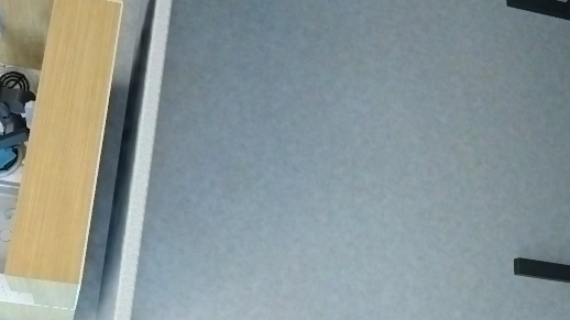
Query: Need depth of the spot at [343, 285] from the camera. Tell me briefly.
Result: Somewhere near 2.75m.
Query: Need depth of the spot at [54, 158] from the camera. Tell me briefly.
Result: Somewhere near 1.49m.
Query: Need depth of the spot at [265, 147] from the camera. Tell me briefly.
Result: Somewhere near 2.83m.
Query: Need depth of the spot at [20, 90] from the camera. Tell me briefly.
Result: Somewhere near 1.71m.
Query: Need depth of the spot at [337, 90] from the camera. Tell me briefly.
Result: Somewhere near 3.02m.
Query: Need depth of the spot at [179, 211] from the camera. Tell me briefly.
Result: Somewhere near 2.63m.
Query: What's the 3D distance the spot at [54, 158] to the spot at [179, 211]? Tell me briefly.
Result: About 1.16m.
